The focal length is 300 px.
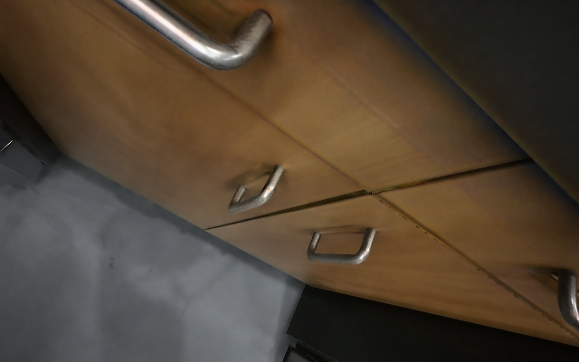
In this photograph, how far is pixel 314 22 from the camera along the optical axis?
116 mm

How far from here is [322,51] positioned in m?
0.126

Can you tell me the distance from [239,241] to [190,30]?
59.6 cm

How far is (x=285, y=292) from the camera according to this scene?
903mm

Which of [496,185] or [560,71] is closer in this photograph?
[560,71]

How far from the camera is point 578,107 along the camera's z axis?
74 mm

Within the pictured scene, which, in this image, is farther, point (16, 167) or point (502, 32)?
point (16, 167)

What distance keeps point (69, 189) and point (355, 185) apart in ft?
2.448

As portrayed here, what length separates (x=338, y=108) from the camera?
0.501 feet

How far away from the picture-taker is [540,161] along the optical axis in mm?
93

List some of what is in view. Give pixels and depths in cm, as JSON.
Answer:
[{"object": "cabinet door", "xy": [336, 255], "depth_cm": 30.3}]

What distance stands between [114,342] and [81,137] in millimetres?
516

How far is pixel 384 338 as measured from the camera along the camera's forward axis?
0.578 m

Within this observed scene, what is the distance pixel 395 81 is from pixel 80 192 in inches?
31.77

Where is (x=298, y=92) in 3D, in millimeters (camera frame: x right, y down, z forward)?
(5, -46, 155)

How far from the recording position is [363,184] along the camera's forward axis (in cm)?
21.2

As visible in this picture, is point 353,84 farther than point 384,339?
No

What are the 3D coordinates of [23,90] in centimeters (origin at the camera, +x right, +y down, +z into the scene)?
(-32.0, -10.9, 36.1)
